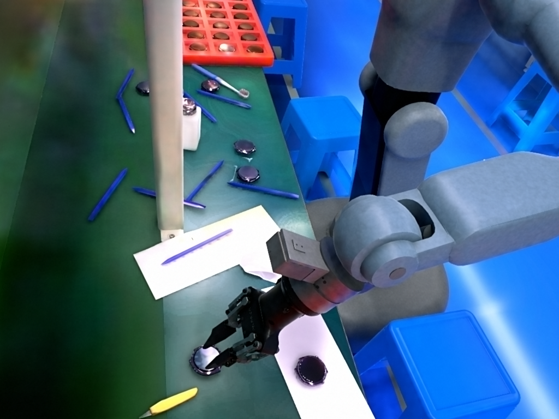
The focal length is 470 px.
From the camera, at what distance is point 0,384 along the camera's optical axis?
63.7 cm

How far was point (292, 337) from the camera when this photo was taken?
0.753 m

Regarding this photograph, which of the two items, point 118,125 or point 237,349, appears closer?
point 237,349

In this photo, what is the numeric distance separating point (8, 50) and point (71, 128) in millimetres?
358

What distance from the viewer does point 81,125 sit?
1.026 m

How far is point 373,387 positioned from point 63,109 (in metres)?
1.228

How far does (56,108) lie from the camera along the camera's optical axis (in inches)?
41.34

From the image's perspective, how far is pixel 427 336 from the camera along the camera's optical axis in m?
1.158

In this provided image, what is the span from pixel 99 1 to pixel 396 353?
1327 mm

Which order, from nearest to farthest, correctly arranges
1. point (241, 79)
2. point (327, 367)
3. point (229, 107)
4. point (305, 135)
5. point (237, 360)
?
1. point (237, 360)
2. point (327, 367)
3. point (229, 107)
4. point (241, 79)
5. point (305, 135)

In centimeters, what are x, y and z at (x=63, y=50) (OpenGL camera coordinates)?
(-56.2, 41.5, -121.4)

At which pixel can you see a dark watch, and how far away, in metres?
[243, 145], 1.045 metres

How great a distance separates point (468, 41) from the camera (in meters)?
0.923

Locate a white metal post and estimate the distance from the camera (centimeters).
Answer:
(161, 45), 60.0 centimeters

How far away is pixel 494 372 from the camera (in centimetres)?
111.8

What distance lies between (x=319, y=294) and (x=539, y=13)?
515 mm

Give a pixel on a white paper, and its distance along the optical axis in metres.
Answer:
(226, 250), 0.851 metres

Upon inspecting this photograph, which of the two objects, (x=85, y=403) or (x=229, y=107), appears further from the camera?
(x=229, y=107)

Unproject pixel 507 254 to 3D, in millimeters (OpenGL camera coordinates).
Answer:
(1000, -198, -2045)

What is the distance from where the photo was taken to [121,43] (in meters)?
1.282
